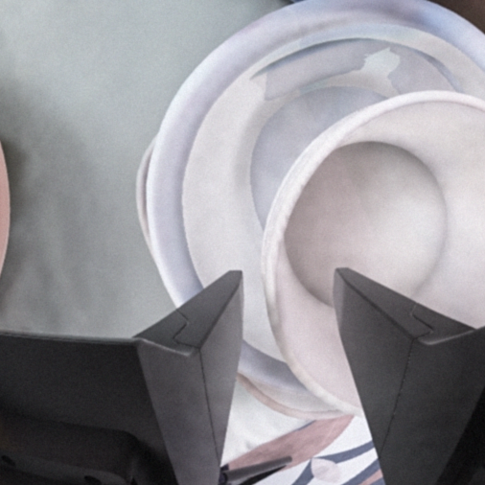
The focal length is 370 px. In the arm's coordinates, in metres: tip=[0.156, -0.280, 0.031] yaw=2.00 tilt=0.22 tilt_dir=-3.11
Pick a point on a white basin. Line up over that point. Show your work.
White basin: pixel (321, 63)
Where the gripper would land: (280, 270)
Gap right in the picture ≈ 0.027 m
Gap up in the picture ≈ 0.088 m
Picture right, in the arm's axes = (cos(yaw), sin(yaw)) = (cos(2.00), sin(2.00)) = (-0.416, 0.909)
Picture up, in the arm's axes = (-sin(yaw), cos(yaw)) = (-0.909, -0.416)
Move = gap right * picture right + gap up * picture up = 0.027 * (-0.416, 0.909) + 0.088 * (-0.909, -0.416) = (-0.091, -0.012) m
New position = tip + move = (0.156, -0.280) + (-0.091, -0.012) = (0.065, -0.292) m
Length of the move = sqrt((-0.091)^2 + (-0.012)^2) = 0.092 m
Lined up already (within 0.02 m)? 0.092 >= 0.02, so no
